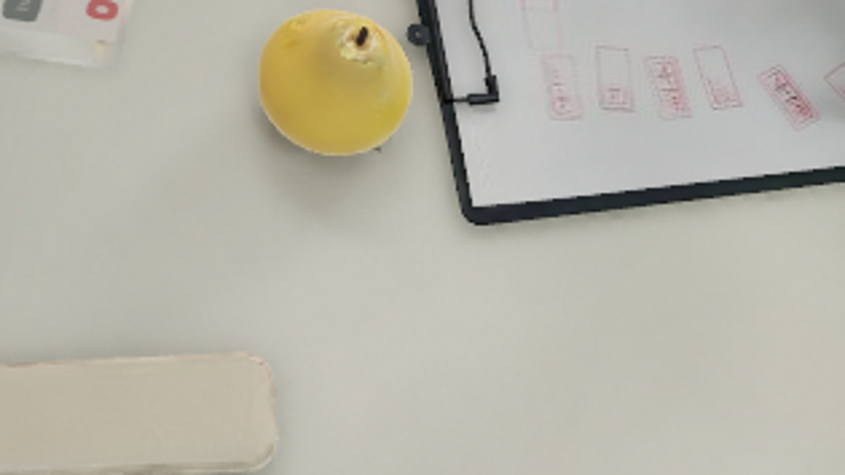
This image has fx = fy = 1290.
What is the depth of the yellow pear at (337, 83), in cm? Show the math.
Physical size ≈ 7.5 cm
Endpoints: (258, 83), (413, 83)
Size in the image = 413 - 258 = 155 px
Distance from the camera = focal length * physical size / size in the image = 1290 * 7.5 / 155 = 62.4 cm
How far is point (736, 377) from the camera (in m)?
0.640
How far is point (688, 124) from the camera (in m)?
0.694
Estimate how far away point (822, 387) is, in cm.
64.5
